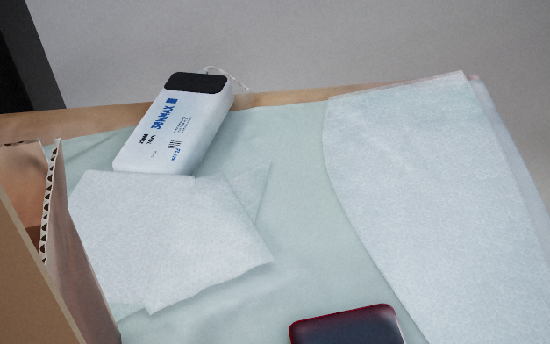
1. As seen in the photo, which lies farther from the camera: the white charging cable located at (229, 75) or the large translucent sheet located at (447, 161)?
the white charging cable
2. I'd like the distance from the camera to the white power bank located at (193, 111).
approximately 26.3 in
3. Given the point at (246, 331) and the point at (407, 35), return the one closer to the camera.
the point at (246, 331)
